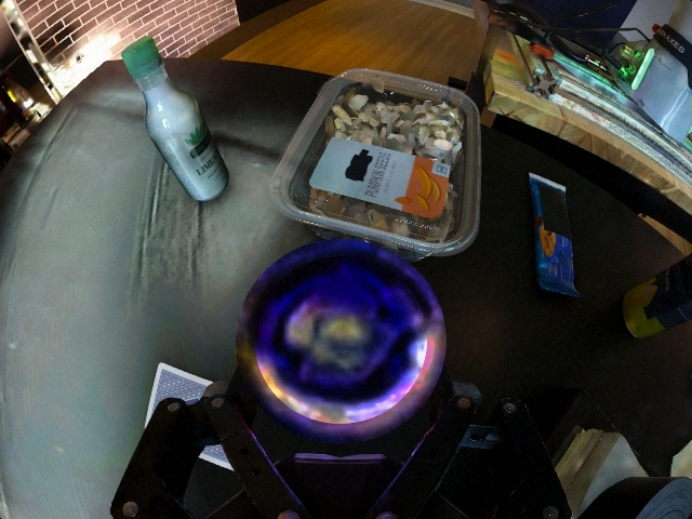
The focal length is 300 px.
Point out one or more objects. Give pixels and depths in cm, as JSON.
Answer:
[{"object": "clear plastic container", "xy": [338, 167], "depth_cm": 19.6}, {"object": "blue snack bar", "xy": [545, 226], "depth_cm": 24.0}, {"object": "green capped bottle", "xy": [191, 162], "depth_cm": 21.6}, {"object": "blue lidded container", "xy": [350, 375], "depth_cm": 11.0}]

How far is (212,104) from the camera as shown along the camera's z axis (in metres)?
0.34

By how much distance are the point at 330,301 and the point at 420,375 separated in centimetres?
4.8

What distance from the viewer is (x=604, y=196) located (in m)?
0.28

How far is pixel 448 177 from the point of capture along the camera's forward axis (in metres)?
0.19

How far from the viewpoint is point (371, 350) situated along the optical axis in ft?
0.37

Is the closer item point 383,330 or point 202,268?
point 383,330

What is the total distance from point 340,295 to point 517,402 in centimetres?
8.6

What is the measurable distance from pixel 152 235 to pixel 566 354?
0.40 metres

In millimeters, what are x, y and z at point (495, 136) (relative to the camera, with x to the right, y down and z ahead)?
(181, -149, 308)

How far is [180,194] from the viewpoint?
27.3 cm

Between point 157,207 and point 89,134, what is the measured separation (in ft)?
0.97

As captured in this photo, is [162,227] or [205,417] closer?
[205,417]

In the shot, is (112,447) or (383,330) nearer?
(383,330)

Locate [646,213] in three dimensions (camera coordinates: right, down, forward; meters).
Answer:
(0.513, -0.079, 0.319)

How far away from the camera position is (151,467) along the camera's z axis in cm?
6.6

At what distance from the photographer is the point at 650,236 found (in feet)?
0.83

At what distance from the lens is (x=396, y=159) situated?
19.9cm
